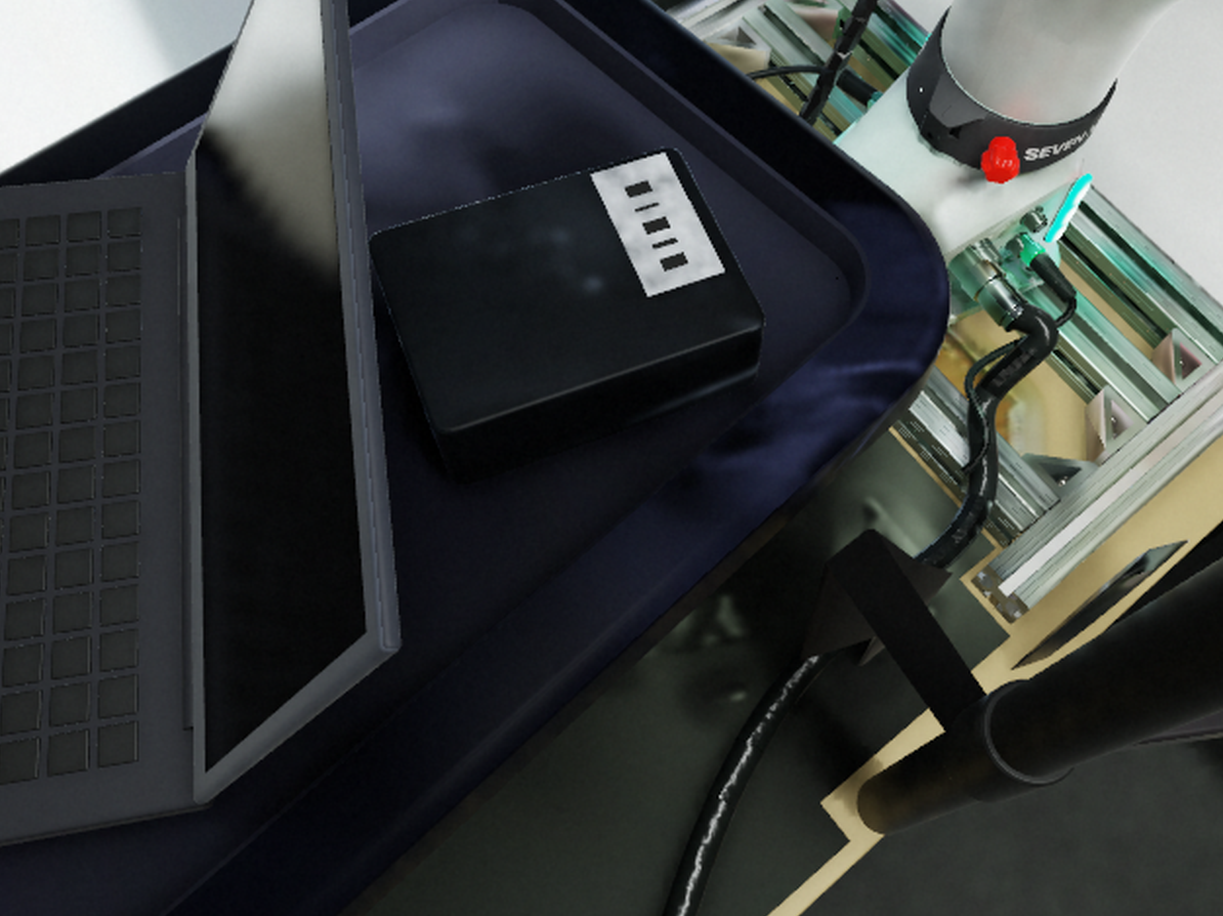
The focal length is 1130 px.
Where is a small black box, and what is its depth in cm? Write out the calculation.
Pixel: (505, 348)
Endpoints: (408, 363), (732, 250)
Apparent size = √((732 − 408)² + (363 − 250)²) = 343 px
Physical size ≈ 15.4 cm
Depth = focal length × physical size ÷ apparent size = 1130 × 15.4 ÷ 343 = 50.7 cm
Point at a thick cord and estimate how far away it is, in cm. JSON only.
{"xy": [700, 840], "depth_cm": 64.8}
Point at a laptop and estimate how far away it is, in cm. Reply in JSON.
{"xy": [94, 454], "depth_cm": 49.3}
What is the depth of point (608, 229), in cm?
52.8
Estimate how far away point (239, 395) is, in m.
0.431
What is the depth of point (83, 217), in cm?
53.9
